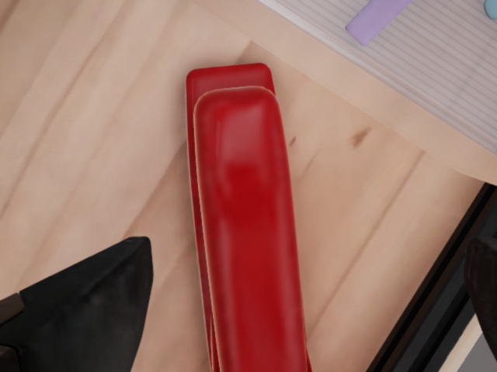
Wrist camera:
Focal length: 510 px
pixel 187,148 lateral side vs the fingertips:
left
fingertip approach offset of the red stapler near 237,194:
2.5 inches
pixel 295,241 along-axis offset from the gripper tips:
2.6 inches
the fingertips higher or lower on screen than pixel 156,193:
lower
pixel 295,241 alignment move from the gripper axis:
right by 0.1 inches, then down by 1.1 inches
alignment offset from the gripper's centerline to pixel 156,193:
left by 2.3 inches, then down by 1.1 inches
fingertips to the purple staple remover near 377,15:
5.4 inches
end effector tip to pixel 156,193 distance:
5.3 inches
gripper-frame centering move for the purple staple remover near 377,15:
right by 1.5 inches, then up by 1.9 inches
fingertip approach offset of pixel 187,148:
4.8 inches
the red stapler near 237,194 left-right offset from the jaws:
left by 0.7 inches
